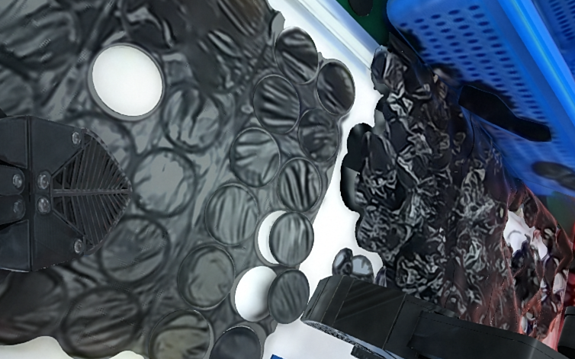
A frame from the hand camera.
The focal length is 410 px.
**Tell me the distance between the spot at pixel (386,116) and the dark grey disc at pixel (297,232). (Unit: inches) Digits only.**
5.4

**How far away from the viewer does the dark grey disc at pixel (297,232) sit in inches? Digits only.**
11.4

**how far between the spot at pixel (1,18) and the spot at pixel (389,103)
(Unit: inches) Digits only.**
11.0

**Say whether the spot at pixel (309,84) sits closer to the lens than the spot at pixel (464,329) does.**
nope

